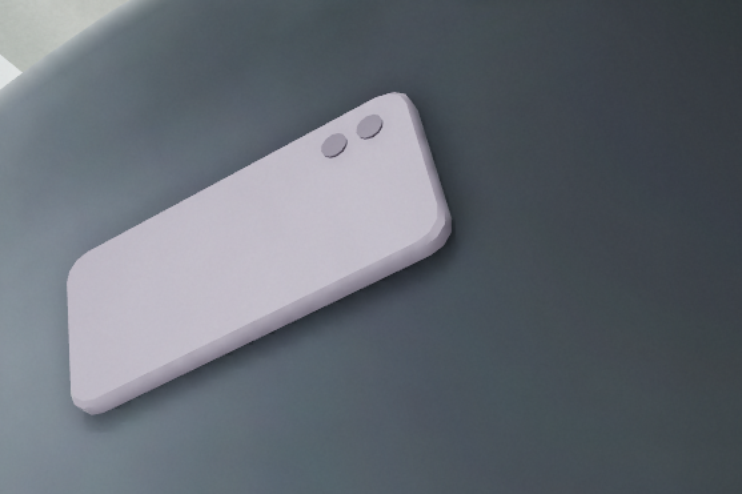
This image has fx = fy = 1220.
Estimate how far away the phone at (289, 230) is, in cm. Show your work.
Actual span ≈ 14.7 cm
Opposite edges: (69, 337), (434, 161)
Span in pixels = √((434 − 69)² + (337 − 161)²) = 405 px
Depth = focal length × actual span ÷ span in pixels = 1220 × 14.7 ÷ 405 = 44.3 cm
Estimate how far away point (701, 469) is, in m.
0.31
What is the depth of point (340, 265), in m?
0.39
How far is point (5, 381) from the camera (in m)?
0.47
